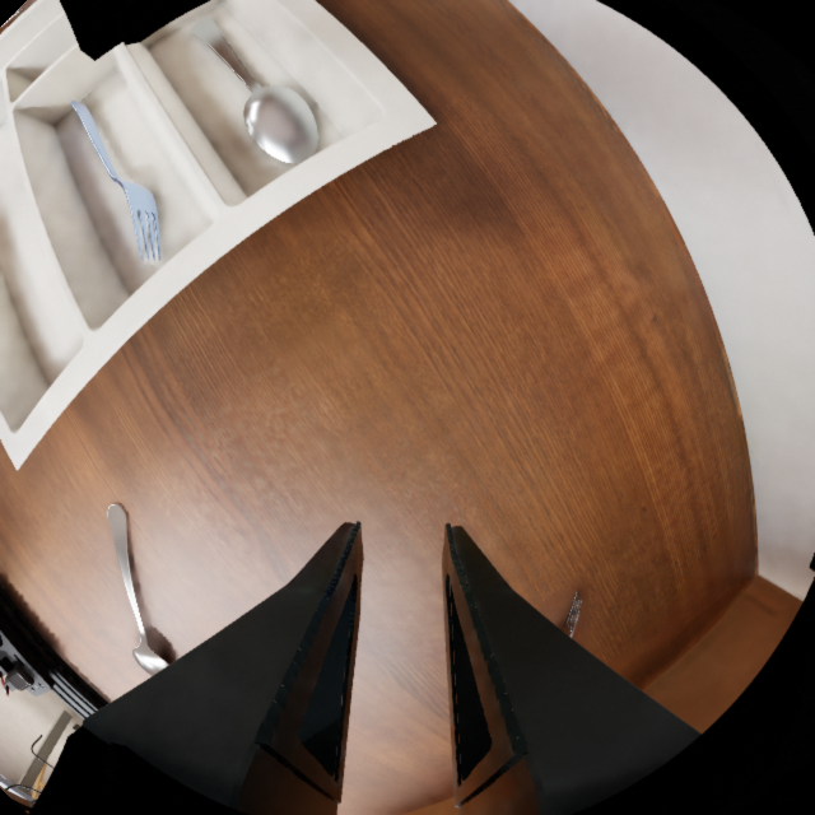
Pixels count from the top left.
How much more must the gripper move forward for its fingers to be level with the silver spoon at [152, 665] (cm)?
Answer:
3.6
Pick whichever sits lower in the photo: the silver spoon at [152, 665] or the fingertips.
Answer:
the silver spoon at [152, 665]
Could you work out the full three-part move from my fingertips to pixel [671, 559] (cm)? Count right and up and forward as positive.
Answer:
[+26.2, -18.7, +13.4]
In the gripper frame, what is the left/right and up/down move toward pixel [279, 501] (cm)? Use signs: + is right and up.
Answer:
[-8.3, -8.0]
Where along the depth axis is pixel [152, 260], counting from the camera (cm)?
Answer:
19.8
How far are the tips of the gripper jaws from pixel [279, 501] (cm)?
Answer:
16.2
